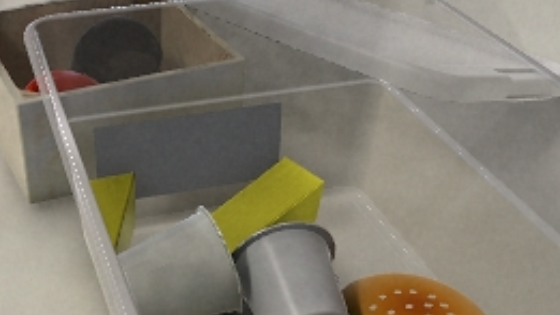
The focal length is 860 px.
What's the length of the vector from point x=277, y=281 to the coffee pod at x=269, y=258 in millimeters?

approx. 12 mm

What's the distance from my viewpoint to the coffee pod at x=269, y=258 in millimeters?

approx. 365 mm

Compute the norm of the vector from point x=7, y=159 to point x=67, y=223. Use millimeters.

approx. 73 mm

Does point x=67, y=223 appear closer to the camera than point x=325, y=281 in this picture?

no

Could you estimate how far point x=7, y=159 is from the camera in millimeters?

approx. 494 mm

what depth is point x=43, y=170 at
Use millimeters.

approx. 456 mm

